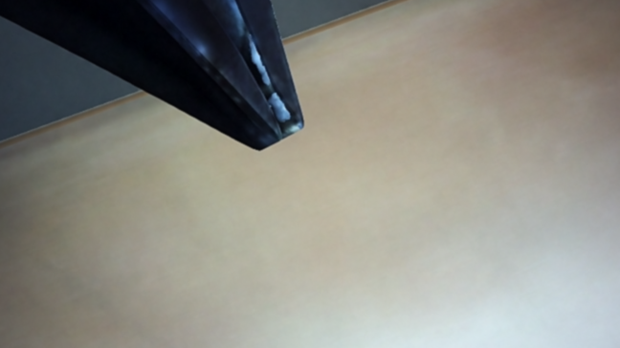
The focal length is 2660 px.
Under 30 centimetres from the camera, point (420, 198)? nope
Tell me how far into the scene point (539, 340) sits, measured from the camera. 82.2 centimetres
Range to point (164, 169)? 78.3 centimetres
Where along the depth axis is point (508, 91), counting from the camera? 85.8 centimetres
